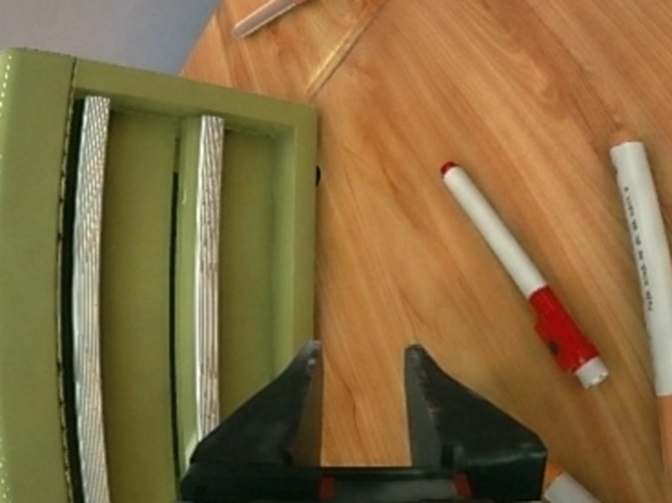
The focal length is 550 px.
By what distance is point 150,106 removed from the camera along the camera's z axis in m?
0.26

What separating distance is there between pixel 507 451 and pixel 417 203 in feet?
0.53

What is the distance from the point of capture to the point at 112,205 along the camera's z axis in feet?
0.85

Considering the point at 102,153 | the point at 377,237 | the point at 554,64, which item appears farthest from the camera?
the point at 377,237

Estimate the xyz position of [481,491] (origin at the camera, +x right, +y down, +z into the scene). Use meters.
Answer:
(0.033, 0.055, 0.116)

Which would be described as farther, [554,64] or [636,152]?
[554,64]

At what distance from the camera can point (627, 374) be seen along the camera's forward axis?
6.95 inches

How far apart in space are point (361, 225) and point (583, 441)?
0.16m

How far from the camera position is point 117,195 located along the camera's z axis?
0.26 m

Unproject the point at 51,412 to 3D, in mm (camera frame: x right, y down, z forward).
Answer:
(-126, 71, 217)

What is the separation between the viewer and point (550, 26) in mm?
205

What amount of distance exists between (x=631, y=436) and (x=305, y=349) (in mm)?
122

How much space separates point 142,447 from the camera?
0.863 ft

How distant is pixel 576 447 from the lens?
0.19 meters

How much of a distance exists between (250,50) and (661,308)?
1.110 ft

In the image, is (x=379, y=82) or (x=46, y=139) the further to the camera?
(x=379, y=82)

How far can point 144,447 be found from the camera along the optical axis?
264 millimetres

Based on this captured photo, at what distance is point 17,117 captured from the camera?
0.21 meters

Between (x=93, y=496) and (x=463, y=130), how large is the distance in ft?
0.80

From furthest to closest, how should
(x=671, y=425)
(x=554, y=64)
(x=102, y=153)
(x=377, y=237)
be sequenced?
1. (x=377, y=237)
2. (x=102, y=153)
3. (x=554, y=64)
4. (x=671, y=425)

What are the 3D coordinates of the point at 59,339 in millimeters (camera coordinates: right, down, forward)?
(-122, 39, 222)

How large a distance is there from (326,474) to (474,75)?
0.620ft
